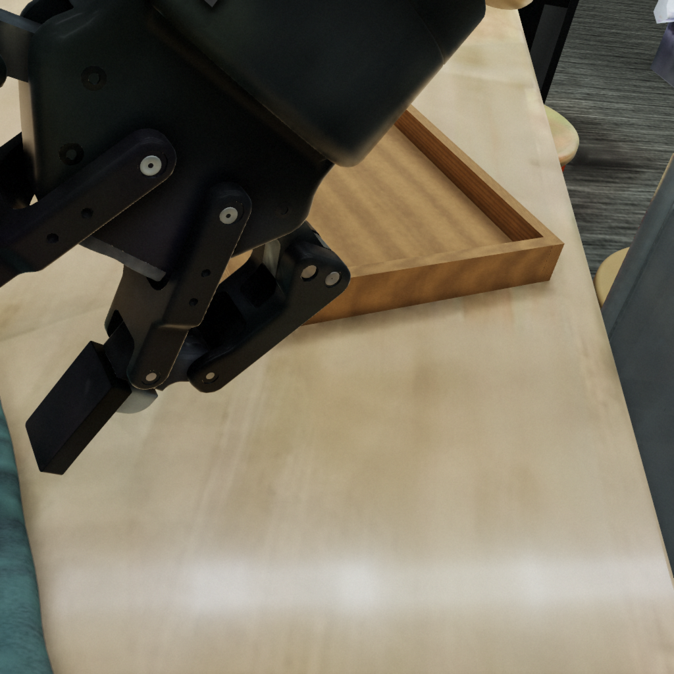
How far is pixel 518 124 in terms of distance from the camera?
1.840ft

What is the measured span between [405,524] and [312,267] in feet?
0.365

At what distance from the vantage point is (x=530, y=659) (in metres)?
0.232

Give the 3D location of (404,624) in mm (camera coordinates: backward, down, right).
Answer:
(-235, 95, 22)

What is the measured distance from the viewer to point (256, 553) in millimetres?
247

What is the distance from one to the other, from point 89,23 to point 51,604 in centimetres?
17.4

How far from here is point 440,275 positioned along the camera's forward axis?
1.180 feet

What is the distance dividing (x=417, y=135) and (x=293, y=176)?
0.320 metres

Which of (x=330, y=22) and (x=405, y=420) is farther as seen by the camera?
(x=405, y=420)

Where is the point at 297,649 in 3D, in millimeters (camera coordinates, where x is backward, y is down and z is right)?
(-224, 98, -13)

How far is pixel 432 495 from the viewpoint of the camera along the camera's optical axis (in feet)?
0.907

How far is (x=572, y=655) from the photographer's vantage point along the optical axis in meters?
0.235

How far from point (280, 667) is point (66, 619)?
6.8 centimetres

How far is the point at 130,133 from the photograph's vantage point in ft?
0.507

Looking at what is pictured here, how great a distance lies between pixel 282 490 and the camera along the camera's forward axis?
0.269m

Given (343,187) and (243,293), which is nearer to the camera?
(243,293)

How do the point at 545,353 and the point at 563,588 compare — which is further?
the point at 545,353
